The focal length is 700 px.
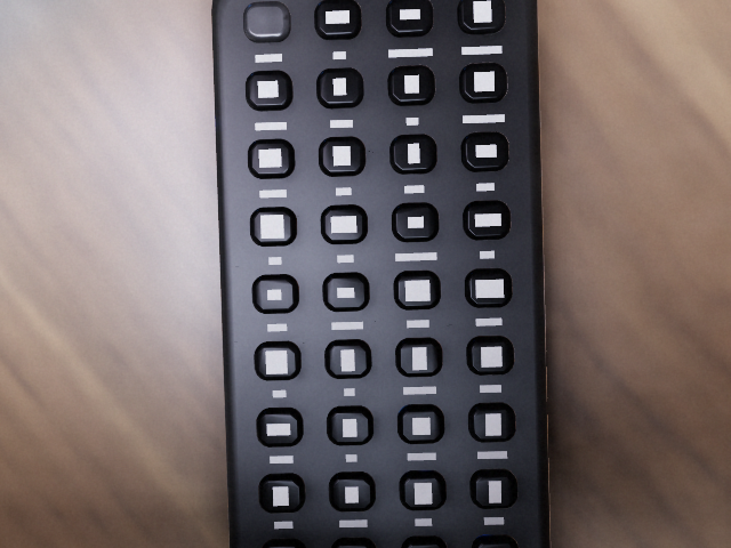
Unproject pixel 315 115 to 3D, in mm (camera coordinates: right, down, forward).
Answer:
(-7, -22, 95)

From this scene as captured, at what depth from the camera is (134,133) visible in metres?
0.113

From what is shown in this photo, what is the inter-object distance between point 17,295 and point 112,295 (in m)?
0.016

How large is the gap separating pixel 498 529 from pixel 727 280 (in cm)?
5.5

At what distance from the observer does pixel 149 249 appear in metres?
0.114

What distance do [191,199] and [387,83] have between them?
3.9cm

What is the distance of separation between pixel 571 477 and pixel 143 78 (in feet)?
0.313

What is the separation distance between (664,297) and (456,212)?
42 millimetres

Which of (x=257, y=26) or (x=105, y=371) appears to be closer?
(x=257, y=26)

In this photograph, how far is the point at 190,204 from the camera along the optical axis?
0.372 feet

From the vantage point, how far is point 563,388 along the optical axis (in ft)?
0.373

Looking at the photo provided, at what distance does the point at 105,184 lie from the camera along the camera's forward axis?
0.372 feet

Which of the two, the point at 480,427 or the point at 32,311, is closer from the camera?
the point at 480,427

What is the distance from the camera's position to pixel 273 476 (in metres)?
0.096

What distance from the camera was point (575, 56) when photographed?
110 millimetres

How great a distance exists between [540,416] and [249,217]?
4.8 centimetres

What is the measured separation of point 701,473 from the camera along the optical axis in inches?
4.50

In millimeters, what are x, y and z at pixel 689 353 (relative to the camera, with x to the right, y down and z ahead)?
(53, 13, 113)

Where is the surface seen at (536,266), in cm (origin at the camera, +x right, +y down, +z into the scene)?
(2.3, -0.1, 9.5)

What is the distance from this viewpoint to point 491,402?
0.095 metres
